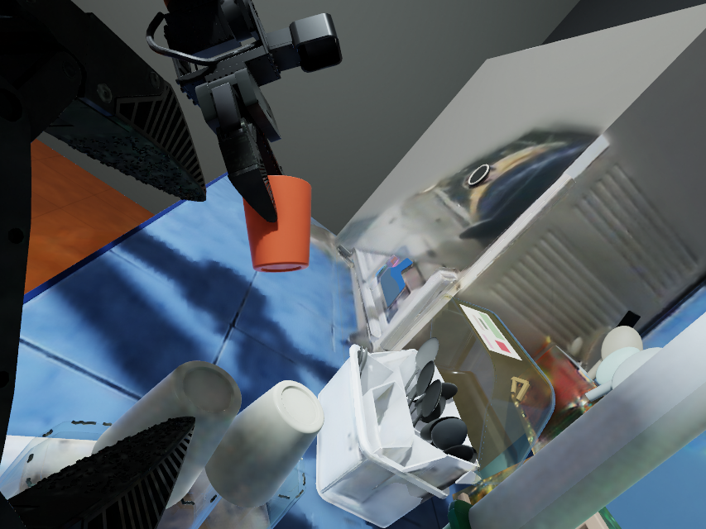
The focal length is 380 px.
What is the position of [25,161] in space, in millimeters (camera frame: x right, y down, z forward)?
(-59, -19, 73)

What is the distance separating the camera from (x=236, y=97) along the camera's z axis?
0.382 m

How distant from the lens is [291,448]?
0.298m

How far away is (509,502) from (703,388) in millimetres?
66

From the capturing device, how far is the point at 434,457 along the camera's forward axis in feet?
1.439

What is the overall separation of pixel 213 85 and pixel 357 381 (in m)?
0.391

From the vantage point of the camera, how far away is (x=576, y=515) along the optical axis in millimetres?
109

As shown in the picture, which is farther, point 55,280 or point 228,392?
point 55,280

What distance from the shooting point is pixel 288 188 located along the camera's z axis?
0.368m

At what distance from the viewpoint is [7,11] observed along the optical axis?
8.8 centimetres

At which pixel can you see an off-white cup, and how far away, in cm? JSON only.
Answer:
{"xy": [242, 462], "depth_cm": 29.9}

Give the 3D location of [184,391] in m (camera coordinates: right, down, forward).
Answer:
(-0.109, 0.082, 0.255)

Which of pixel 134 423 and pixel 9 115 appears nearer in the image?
pixel 9 115

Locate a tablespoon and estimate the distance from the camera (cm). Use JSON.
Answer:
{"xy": [445, 439], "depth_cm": 43.5}

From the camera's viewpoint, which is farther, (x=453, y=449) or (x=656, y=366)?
(x=453, y=449)

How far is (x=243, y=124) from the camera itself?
34.6cm

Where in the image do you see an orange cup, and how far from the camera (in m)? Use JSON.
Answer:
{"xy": [268, 246], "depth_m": 0.361}

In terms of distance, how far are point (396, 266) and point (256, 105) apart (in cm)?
50.0

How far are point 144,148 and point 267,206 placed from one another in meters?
0.218

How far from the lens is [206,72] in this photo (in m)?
0.405
